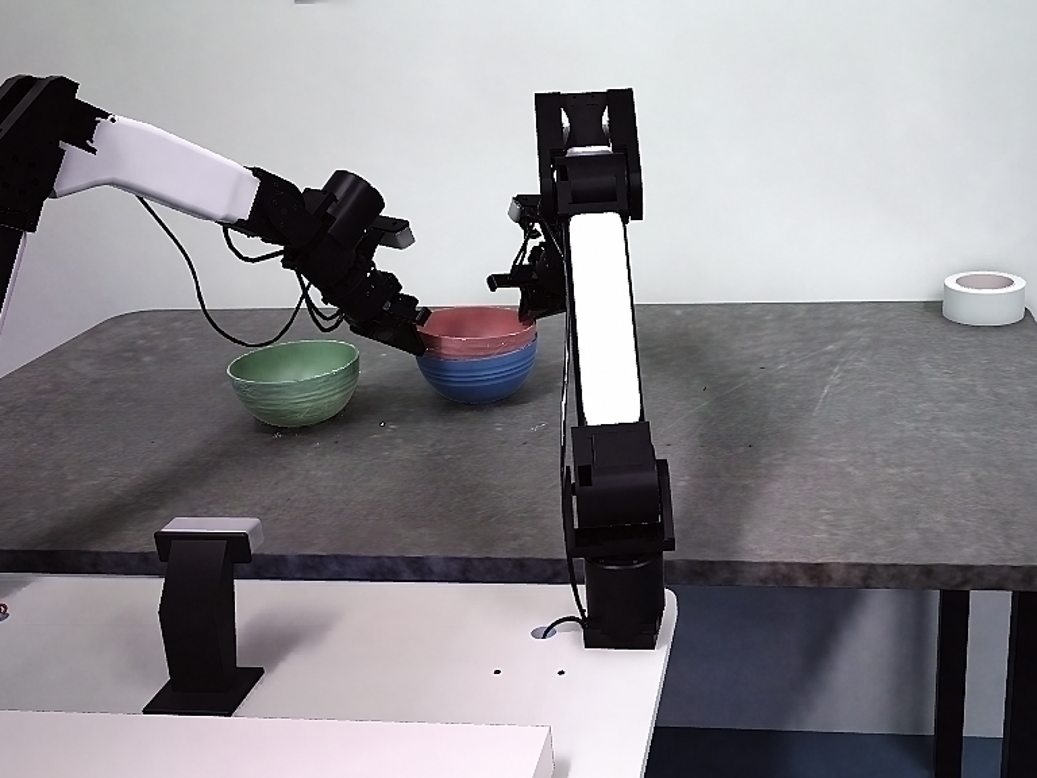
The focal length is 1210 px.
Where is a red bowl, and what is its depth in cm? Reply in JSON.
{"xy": [480, 330], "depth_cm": 149.5}
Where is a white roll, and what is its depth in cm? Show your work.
Location: (972, 293)
Edges: (943, 299), (1024, 299)
Apparent span = 1024 - 943 = 81 px
Actual span: about 10.5 cm
Distance = focal length * actual span / apparent span = 1210 * 10.5 / 81 = 156.9 cm
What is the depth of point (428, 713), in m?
0.851
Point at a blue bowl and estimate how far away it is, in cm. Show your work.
Location: (489, 389)
Edges: (429, 384), (533, 364)
Apparent span = sqrt((533 - 429)^2 + (384 - 364)^2) = 106 px
Actual span: about 12.2 cm
Distance = focal length * actual span / apparent span = 1210 * 12.2 / 106 = 139.3 cm
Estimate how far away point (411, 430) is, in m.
1.368
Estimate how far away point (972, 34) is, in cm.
160.5
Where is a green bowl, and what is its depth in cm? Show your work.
Location: (285, 391)
Edges: (230, 384), (356, 384)
Apparent span = 356 - 230 = 126 px
Actual span: about 13.5 cm
Distance = focal length * actual span / apparent span = 1210 * 13.5 / 126 = 129.6 cm
